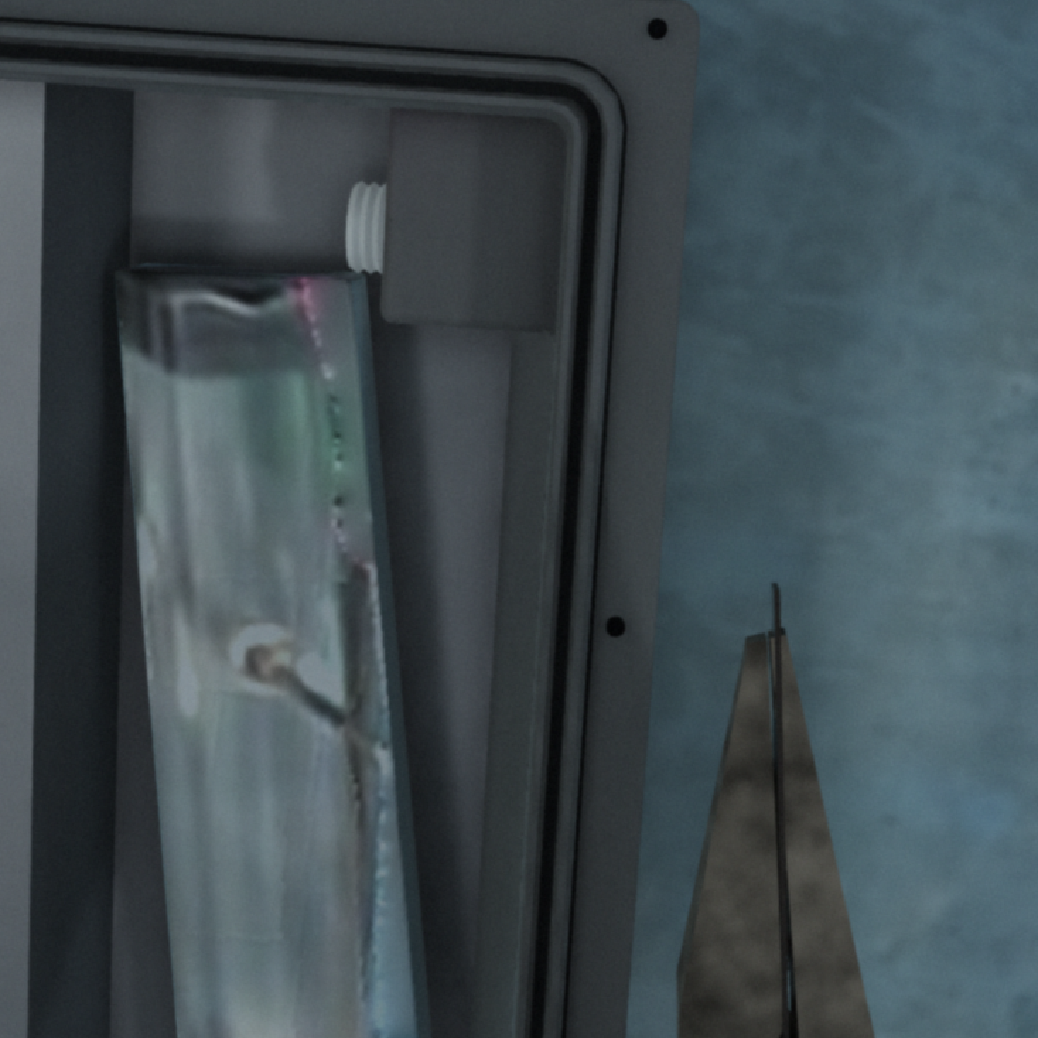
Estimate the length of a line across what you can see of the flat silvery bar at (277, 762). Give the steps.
Physical span ≈ 3.4 cm
Edges: (155, 773), (407, 752)
Span in pixels = √((407 - 155)² + (773 - 752)²) = 253 px
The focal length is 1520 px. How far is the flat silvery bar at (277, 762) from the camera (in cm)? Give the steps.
Depth = focal length × physical span / span in pixels = 1520 × 3.4 / 253 = 20.4 cm
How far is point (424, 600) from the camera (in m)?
0.216
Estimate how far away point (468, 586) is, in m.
0.216
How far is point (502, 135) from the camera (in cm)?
18.6
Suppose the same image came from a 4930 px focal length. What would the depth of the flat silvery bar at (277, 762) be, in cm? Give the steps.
Depth = focal length × physical span / span in pixels = 4930 × 3.4 / 253 = 66.3 cm
